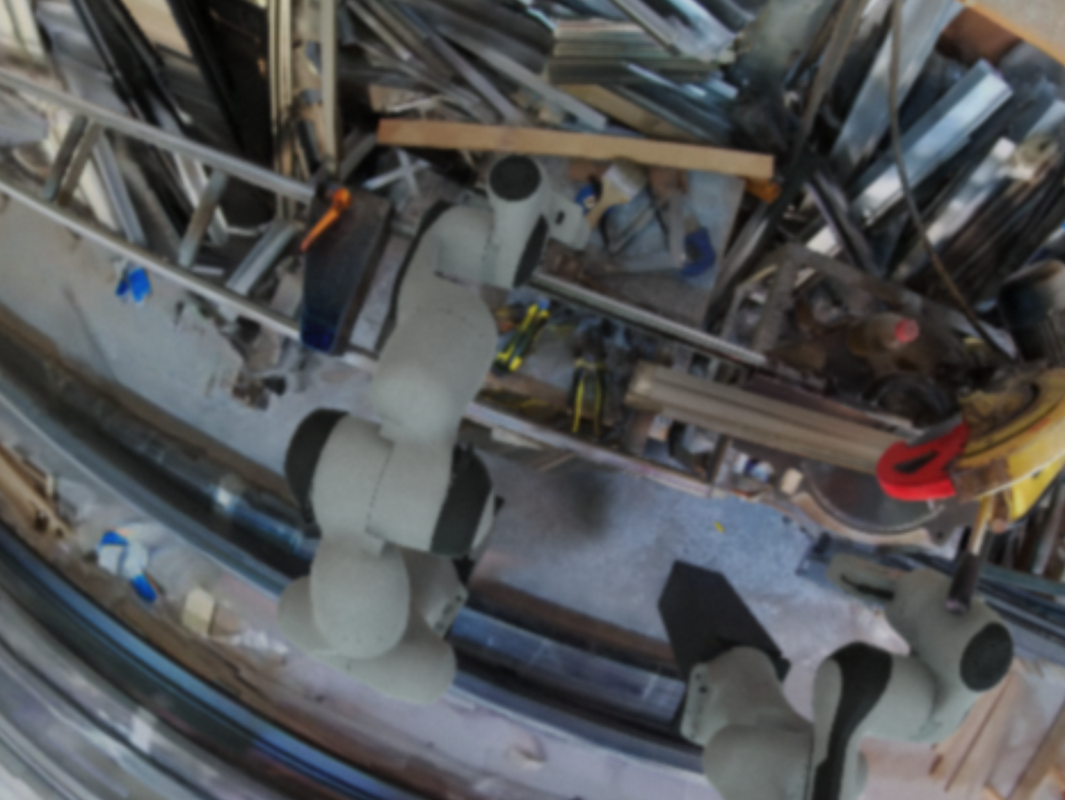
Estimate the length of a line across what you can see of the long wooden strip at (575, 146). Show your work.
Real size ≈ 74.0 cm
Endpoints: (379, 129), (772, 164)
Size in the image = sqrt((772 - 379)^2 + (164 - 129)^2) = 395 px
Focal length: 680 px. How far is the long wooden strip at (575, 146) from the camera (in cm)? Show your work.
Depth = focal length * real size / size in the image = 680 * 74.0 / 395 = 127.4 cm
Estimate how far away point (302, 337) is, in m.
1.008
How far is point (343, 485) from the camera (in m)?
0.576
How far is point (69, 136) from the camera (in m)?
1.076
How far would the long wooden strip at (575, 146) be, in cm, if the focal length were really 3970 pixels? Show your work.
Depth = focal length * real size / size in the image = 3970 * 74.0 / 395 = 743.7 cm
